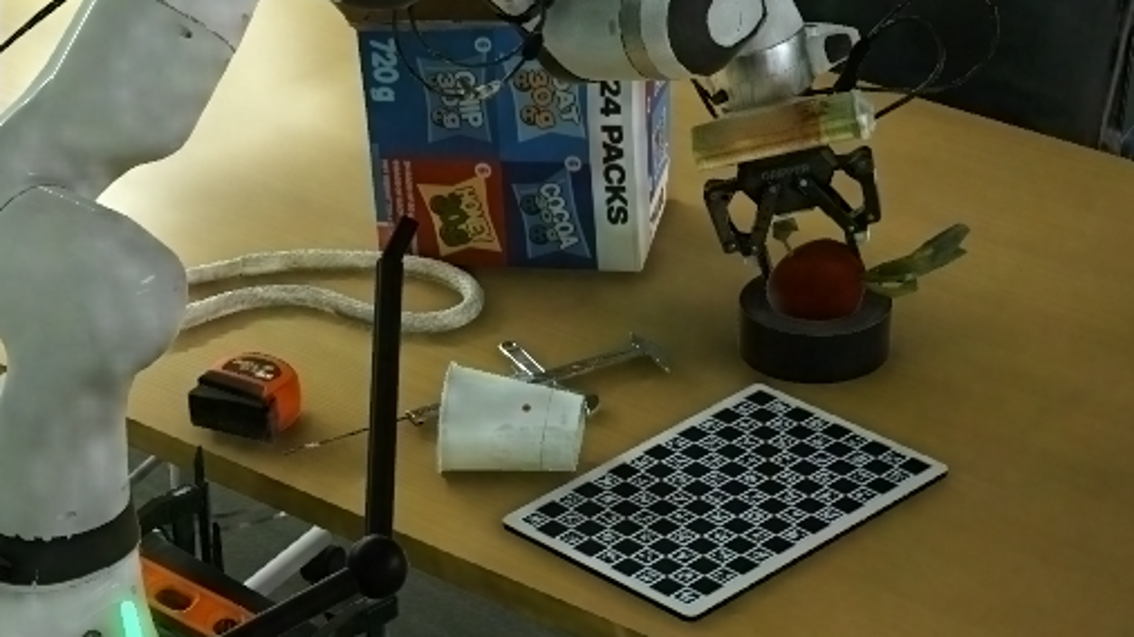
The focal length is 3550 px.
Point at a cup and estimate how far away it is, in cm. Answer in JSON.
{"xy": [525, 422], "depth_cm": 278.8}
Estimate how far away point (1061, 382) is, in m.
2.904
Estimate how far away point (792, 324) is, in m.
2.925
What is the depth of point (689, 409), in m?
2.901
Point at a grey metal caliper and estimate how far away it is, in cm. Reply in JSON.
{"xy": [646, 346], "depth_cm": 297.8}
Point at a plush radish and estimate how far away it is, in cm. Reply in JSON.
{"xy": [832, 292], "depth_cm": 291.7}
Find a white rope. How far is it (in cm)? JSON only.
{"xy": [346, 310], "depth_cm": 306.8}
